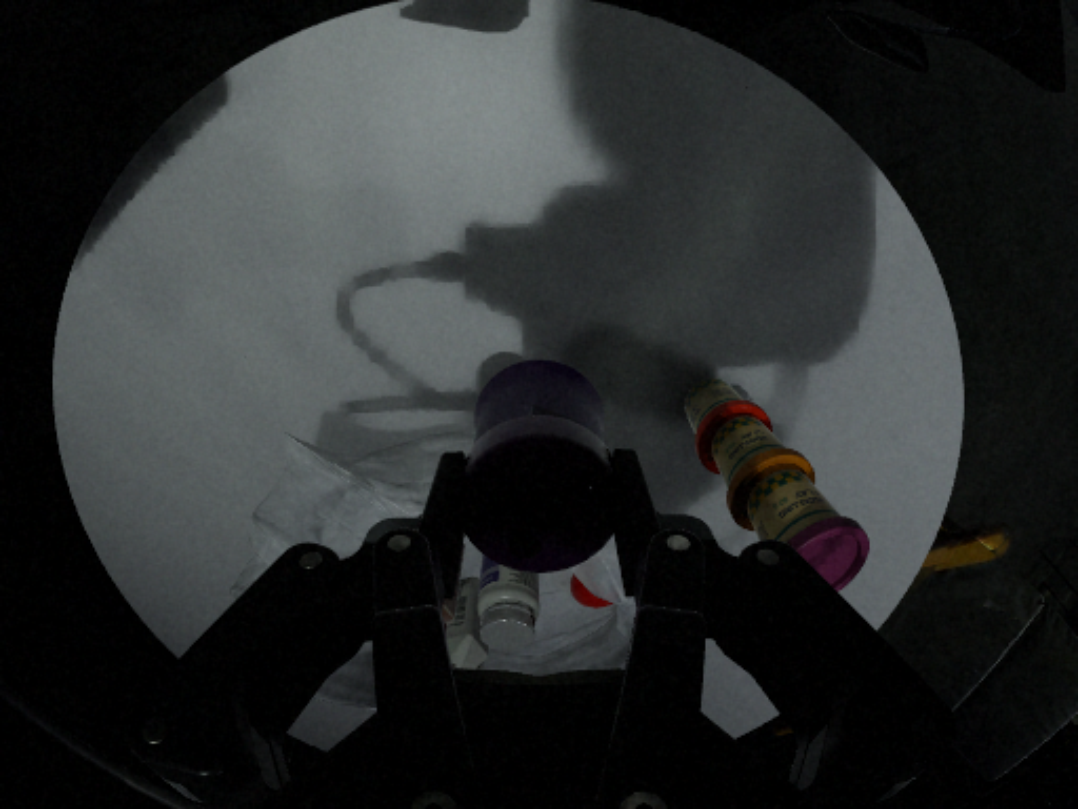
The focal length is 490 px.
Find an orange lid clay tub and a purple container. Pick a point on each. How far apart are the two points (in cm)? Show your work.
Orange lid clay tub: pixel (729, 449), depth ≈ 25.9 cm
Purple container: pixel (506, 399), depth ≈ 14.9 cm
Offset across the image ≈ 11.9 cm
Depth offset = 25.9 - 14.9 = 11.0 cm
Straight-line distance = √(offset across the image² + depth offset²) = √(11.9² + 11.0²) = 16.2 cm
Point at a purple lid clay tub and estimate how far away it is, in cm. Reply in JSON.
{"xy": [782, 510], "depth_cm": 20.5}
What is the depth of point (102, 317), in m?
0.291
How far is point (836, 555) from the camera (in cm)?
18.8
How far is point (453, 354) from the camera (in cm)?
31.7
